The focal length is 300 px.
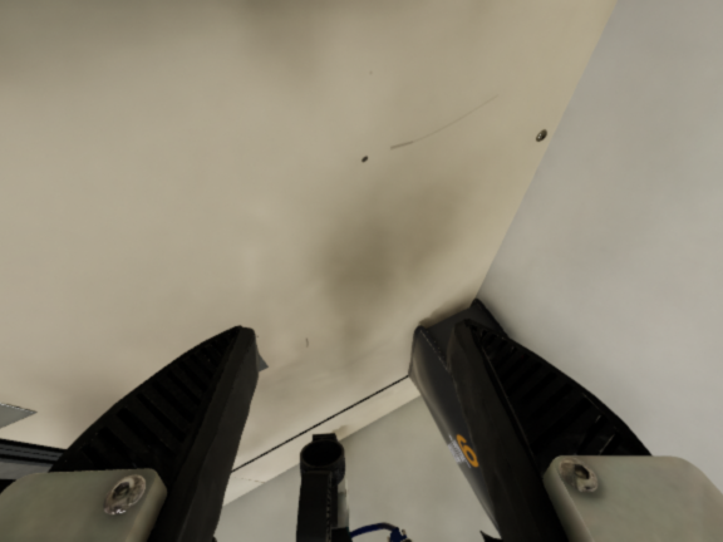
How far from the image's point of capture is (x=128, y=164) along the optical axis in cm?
16.5

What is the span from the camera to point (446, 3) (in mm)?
182

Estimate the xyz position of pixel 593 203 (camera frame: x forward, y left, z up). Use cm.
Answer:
(31.8, -24.0, 7.0)

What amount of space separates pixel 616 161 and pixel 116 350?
479 mm

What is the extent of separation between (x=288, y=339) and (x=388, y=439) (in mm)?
770

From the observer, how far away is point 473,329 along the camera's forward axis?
0.12 meters

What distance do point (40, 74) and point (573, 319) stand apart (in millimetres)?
514

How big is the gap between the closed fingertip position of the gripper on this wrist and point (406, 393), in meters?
0.87

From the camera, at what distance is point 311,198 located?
239 mm

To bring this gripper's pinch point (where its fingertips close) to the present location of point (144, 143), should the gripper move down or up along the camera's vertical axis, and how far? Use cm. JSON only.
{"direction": "up", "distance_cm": 9.9}

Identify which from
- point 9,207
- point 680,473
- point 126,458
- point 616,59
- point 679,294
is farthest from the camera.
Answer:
point 679,294

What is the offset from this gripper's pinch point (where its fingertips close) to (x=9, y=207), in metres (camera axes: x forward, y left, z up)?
(0.025, 0.180, 0.063)

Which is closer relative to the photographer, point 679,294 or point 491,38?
point 491,38

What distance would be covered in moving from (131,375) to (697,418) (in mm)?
561

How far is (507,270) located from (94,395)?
530mm

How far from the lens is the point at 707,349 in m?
0.28

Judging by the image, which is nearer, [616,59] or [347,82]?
[347,82]

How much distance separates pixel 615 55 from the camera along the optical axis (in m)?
0.26

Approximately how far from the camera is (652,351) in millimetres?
322

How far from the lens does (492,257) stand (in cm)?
48.6

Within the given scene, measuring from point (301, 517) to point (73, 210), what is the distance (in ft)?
0.83

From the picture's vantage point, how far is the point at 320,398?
1.939 feet

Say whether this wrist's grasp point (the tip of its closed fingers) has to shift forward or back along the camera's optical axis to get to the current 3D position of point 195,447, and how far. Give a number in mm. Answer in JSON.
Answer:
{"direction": "back", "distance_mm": 49}

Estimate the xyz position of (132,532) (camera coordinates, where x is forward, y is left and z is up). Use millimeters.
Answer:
(58, 44, -51)

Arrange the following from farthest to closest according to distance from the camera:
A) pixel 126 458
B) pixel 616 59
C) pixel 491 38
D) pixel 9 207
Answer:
1. pixel 616 59
2. pixel 491 38
3. pixel 9 207
4. pixel 126 458

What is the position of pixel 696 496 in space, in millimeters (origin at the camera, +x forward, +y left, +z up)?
(62, -68, -46)

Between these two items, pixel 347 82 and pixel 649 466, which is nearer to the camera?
pixel 649 466
